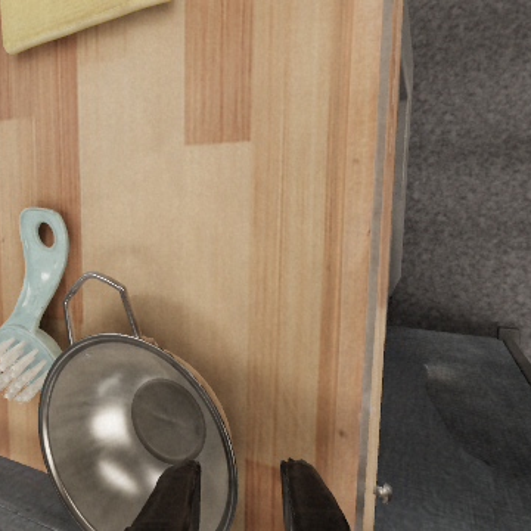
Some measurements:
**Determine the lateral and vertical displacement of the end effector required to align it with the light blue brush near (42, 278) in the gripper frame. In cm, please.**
left by 10.3 centimeters / up by 6.7 centimeters

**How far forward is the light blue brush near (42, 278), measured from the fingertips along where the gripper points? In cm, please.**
7.2 centimeters

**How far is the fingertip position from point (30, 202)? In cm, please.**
17.4 centimeters

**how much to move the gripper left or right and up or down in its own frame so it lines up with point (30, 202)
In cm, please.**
left by 11.2 centimeters / up by 10.6 centimeters

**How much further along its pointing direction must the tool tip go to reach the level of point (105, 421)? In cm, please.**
5.1 centimeters

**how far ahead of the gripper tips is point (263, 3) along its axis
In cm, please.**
2.5 centimeters

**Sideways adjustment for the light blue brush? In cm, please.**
left by 10.3 centimeters

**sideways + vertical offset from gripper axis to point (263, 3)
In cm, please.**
right by 0.9 centimeters / up by 17.8 centimeters

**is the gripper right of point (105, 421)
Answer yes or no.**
yes

